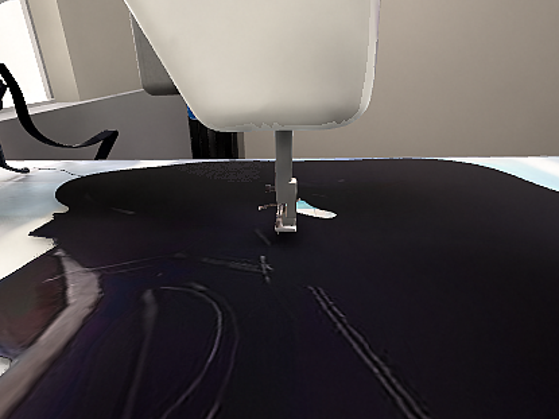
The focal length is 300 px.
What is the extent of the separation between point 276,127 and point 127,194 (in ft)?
0.559

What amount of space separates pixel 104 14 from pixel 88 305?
1.540 meters

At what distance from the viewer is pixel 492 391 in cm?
9.4

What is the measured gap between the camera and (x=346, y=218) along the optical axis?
0.193 m

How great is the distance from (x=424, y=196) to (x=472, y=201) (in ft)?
0.087

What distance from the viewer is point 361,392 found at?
90 millimetres

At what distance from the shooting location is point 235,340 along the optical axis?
103 millimetres

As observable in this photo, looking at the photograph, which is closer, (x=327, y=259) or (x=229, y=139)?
(x=327, y=259)

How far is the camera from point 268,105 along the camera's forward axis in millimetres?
104

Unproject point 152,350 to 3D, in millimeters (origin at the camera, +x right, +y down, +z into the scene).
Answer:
(-43, 46, 96)

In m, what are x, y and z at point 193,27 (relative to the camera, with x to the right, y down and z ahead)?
(-0.028, -0.058, 0.091)

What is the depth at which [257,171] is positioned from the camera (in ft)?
0.931

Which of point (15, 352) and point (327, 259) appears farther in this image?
point (327, 259)

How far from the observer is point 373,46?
0.105 m

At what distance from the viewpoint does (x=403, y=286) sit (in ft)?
0.440

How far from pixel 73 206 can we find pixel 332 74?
20.5 cm

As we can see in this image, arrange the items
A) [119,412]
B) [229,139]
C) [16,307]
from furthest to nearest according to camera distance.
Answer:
[229,139] → [16,307] → [119,412]

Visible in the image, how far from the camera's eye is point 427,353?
104 millimetres

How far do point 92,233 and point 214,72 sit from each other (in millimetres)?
131

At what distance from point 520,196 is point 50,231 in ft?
1.010

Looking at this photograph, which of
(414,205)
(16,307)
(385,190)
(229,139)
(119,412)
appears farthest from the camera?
(229,139)

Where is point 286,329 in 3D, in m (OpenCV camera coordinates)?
(0.001, 0.042, 0.109)

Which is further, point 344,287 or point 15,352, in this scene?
point 344,287
